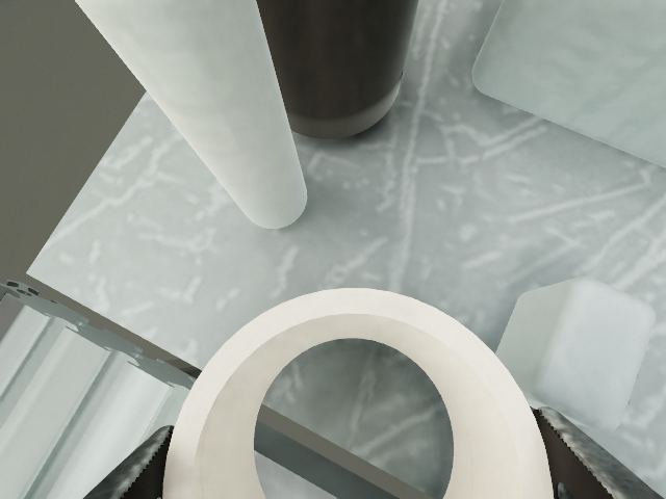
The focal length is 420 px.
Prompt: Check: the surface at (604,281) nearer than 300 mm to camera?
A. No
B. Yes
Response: B

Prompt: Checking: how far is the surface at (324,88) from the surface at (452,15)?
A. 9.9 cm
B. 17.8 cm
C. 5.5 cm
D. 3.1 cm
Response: A

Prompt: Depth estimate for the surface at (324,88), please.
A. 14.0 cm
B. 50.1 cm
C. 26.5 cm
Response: A

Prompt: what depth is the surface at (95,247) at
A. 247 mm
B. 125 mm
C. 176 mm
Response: C

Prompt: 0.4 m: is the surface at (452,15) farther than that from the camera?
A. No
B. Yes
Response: A

